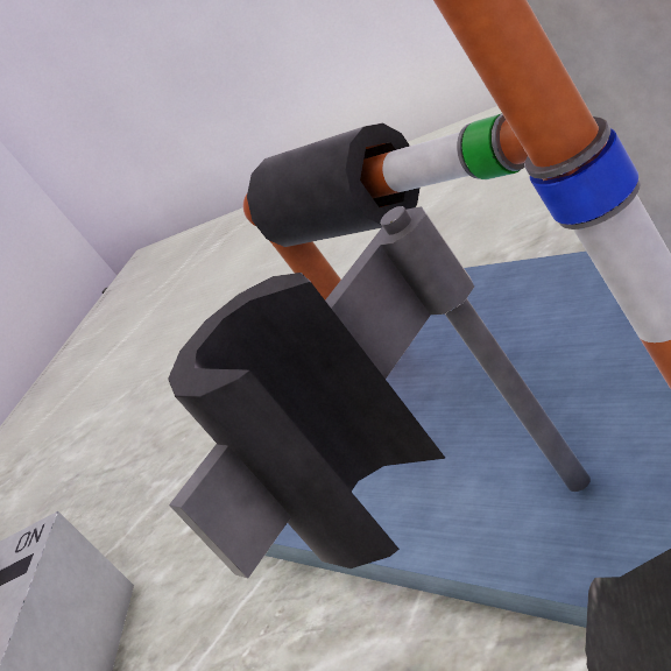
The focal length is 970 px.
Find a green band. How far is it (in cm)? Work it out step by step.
Location: (477, 146)
Edge pixels: (477, 120), (496, 177)
Size in the image = sqrt((496 - 477)**2 + (177 - 120)**2) = 60 px
Physical size ~ 2.1 cm
Depth = focal length * physical size / size in the image = 970 * 2.1 / 60 = 34.0 cm
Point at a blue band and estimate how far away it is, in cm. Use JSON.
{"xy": [606, 176], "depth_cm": 21.5}
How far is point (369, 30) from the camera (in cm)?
63.8
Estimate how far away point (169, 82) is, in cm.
75.0
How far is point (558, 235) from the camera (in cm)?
46.6
